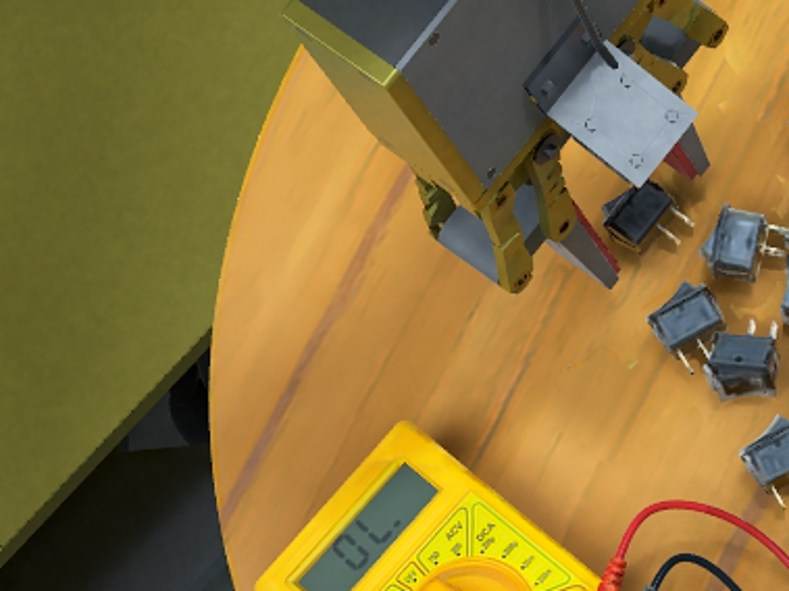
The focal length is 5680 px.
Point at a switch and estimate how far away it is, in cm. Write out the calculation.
Position in the image: (644, 207)
Endpoints: (618, 243), (674, 197)
Size in the image = sqrt((674 - 618)^2 + (243 - 197)^2) = 72 px
True size ≈ 2.2 cm
Depth = focal length * true size / size in the image = 5680 * 2.2 / 72 = 173.6 cm
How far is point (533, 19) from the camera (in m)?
1.55
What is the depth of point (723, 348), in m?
1.70
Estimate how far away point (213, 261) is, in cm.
206.4
